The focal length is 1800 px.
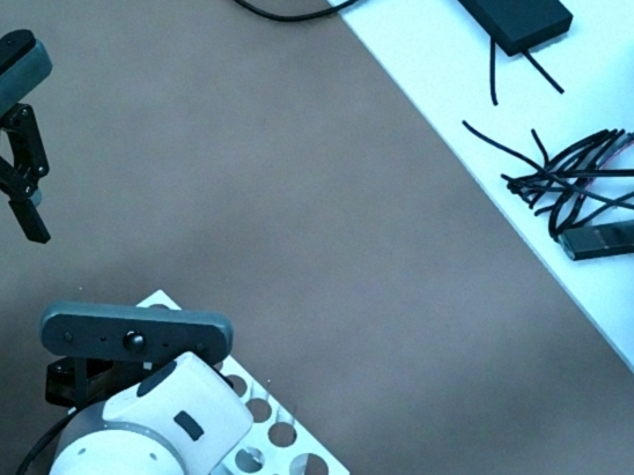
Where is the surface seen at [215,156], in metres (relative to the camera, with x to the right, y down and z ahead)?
(-0.096, -0.077, 1.709)

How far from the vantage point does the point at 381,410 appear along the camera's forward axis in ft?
5.12

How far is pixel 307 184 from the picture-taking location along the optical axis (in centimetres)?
170.1

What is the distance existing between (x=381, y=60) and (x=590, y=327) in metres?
0.36

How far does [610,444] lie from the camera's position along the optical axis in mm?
1567

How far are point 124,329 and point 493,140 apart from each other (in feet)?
2.16

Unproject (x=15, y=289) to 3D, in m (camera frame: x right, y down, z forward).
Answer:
(-0.267, 0.046, 1.596)

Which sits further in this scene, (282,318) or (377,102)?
(377,102)

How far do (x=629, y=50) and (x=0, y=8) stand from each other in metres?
0.64

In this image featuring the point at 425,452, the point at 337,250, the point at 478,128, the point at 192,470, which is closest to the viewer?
the point at 192,470

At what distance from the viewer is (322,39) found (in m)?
1.81

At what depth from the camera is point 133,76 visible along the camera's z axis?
1757 mm

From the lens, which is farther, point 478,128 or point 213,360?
point 478,128

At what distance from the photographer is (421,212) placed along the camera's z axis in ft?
5.56

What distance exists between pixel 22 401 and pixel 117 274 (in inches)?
6.08

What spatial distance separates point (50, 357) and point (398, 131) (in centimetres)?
42.0

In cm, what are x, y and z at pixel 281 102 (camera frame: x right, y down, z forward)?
(-3.4, -13.2, 175.8)

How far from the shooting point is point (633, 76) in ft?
6.01

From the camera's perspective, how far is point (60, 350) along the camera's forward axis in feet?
3.78

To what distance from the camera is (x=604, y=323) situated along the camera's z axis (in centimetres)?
164.6

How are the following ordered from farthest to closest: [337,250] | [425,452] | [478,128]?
[478,128], [337,250], [425,452]

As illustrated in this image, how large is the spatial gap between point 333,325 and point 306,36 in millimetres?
348
